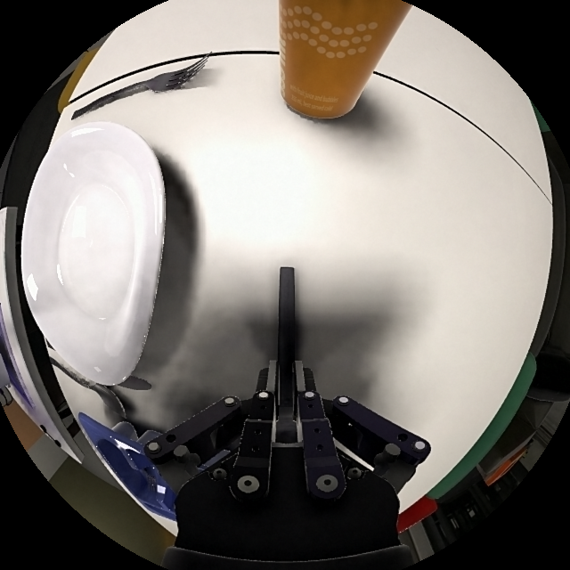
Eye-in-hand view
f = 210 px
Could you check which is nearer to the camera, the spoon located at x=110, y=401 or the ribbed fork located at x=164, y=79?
the ribbed fork

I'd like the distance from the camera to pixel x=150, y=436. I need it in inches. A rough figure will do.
6 in

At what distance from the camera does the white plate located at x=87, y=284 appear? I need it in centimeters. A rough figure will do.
14 cm

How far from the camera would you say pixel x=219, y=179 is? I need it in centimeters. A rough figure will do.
13 cm

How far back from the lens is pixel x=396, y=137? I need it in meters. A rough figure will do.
0.12 m

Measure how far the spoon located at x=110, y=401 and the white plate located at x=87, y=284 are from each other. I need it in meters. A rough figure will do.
0.15 m

